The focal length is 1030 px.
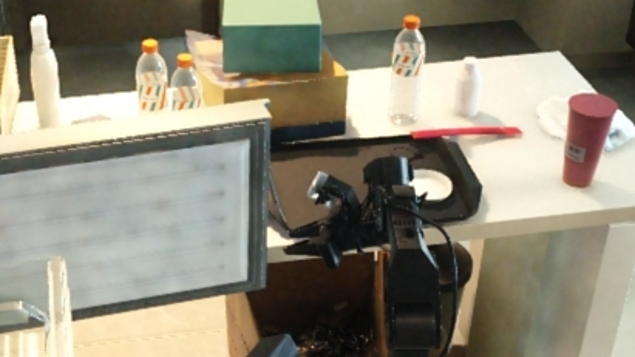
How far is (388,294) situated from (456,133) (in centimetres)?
91.2

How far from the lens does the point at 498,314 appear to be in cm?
253.5

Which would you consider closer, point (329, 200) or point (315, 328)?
point (329, 200)

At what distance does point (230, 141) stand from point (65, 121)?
698 mm

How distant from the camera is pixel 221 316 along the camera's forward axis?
9.763 ft

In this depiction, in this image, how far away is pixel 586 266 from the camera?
216.5cm

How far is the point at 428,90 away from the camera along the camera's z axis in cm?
238.9

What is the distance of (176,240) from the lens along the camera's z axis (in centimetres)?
172.9

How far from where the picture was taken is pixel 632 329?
3.019 meters

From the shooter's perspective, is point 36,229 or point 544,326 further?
point 544,326

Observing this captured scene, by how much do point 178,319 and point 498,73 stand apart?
1.159m

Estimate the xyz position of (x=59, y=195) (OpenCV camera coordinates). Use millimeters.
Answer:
(-409, 28, 1601)

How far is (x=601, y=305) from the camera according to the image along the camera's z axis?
217.0 cm

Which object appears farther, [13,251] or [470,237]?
[470,237]

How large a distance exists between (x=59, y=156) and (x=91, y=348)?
138.7 cm

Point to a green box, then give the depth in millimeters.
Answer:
(247,36), 2113 millimeters

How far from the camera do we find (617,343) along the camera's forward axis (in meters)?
2.969

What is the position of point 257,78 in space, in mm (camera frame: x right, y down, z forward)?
(-126, -210, 2139)

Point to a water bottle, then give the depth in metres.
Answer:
[179, 90], 2.053 metres
